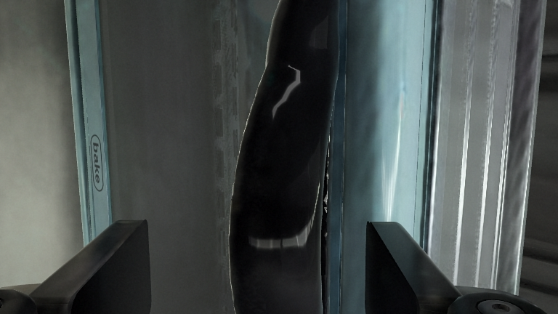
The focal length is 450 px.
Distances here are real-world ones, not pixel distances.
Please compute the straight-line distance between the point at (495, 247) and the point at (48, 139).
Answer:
10.0 inches
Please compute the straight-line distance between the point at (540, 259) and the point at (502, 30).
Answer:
61.9 inches
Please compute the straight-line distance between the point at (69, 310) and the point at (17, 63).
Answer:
8.3 inches
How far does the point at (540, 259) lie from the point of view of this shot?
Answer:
59.6 inches
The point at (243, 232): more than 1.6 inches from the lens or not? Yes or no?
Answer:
Yes
